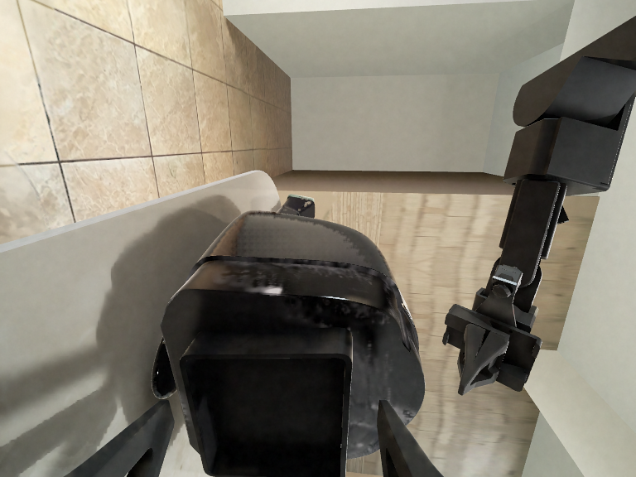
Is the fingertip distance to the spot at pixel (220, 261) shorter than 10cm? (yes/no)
yes

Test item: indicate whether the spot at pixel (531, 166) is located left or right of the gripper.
right

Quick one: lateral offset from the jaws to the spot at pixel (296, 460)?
0.7cm right

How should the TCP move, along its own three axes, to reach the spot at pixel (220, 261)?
2.6cm left, 4.8cm up, 3.6cm forward

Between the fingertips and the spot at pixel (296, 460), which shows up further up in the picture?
the fingertips

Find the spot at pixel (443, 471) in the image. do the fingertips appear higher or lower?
higher

